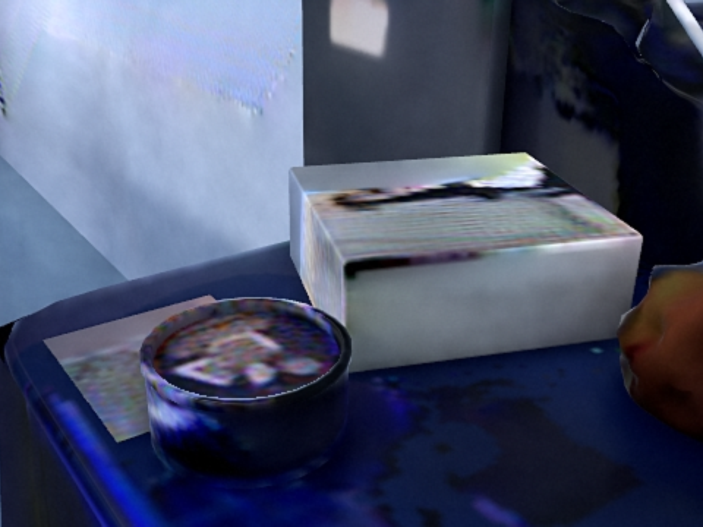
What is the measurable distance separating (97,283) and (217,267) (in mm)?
1187

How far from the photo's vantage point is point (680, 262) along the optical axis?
0.416m

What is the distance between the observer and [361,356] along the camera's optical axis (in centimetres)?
32.1

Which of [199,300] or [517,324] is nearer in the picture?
[517,324]

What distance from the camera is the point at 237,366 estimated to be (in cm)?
27.4

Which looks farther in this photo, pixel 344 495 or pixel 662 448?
pixel 662 448

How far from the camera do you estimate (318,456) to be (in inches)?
10.66

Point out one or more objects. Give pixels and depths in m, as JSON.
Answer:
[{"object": "small round tin", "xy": [217, 363], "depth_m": 0.276}, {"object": "white box", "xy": [415, 281], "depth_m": 0.313}]

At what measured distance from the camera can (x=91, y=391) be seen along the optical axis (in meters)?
0.310

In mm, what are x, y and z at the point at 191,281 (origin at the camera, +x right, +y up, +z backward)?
(-73, -8, -393)

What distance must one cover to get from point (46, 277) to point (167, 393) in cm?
138.3

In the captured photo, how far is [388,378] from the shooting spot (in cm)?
32.1

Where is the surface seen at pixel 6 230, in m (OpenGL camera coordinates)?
(-0.690, 0.066, -1.740)

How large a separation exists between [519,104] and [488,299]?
19.3cm

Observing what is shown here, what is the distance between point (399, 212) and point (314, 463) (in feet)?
0.386

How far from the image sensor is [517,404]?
306 millimetres

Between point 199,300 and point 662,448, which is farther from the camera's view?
point 199,300

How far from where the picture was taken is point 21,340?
34.7 centimetres
